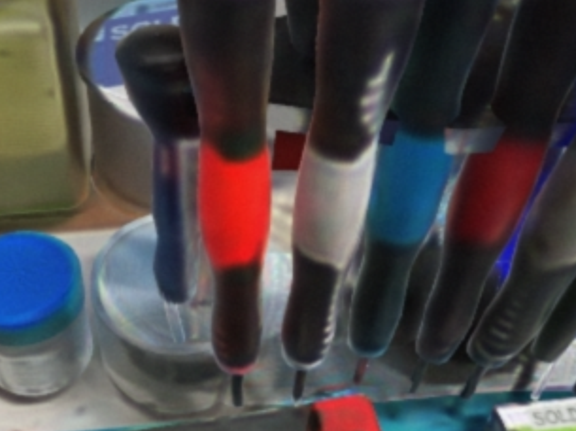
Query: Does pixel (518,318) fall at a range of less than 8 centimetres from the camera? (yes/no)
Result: no
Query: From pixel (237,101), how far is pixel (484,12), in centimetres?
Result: 4.0 centimetres
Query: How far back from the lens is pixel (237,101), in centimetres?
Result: 12.4 centimetres
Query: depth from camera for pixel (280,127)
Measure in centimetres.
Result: 14.1 centimetres
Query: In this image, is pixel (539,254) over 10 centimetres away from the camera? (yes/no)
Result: yes
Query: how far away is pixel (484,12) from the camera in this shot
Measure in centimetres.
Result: 12.3 centimetres
